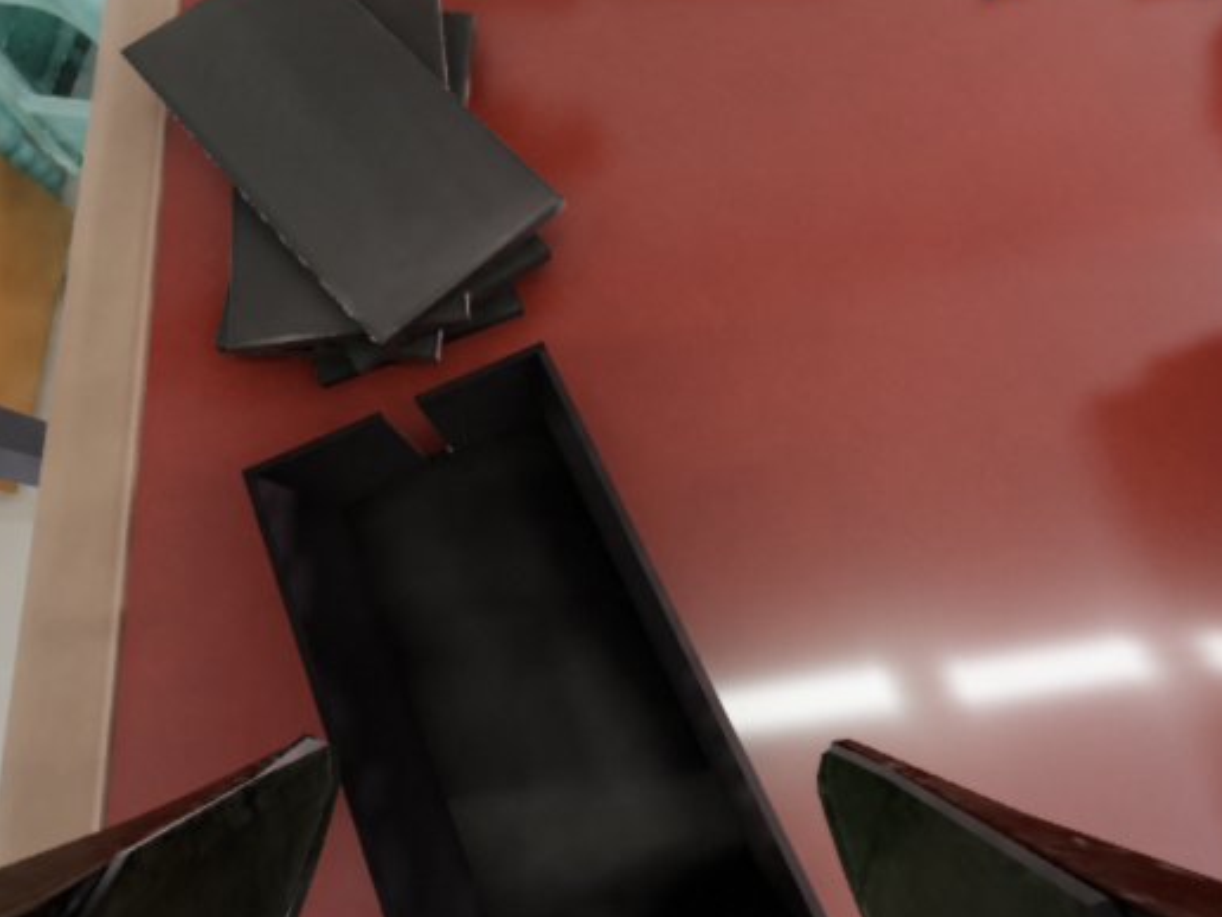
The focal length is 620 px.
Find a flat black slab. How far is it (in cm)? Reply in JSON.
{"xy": [283, 136], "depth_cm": 24.1}
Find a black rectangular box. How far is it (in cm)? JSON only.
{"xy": [564, 809], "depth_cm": 21.1}
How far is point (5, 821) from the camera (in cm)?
21.8
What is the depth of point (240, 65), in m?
0.249
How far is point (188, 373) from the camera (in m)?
0.260
